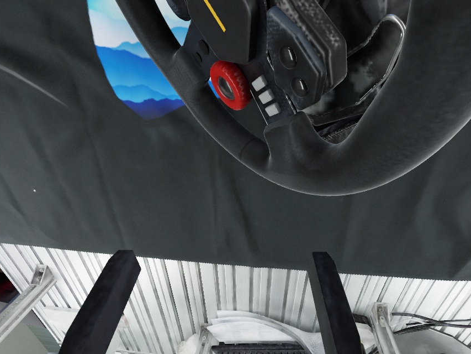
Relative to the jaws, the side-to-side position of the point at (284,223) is 7.7 cm to the right.
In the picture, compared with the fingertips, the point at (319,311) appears lower.
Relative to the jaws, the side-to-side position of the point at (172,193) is 12.5 cm to the left.
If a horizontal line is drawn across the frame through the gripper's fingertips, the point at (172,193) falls above it.
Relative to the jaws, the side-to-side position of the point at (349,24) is 8.2 cm to the right.
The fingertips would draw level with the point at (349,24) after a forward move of 11.8 cm.
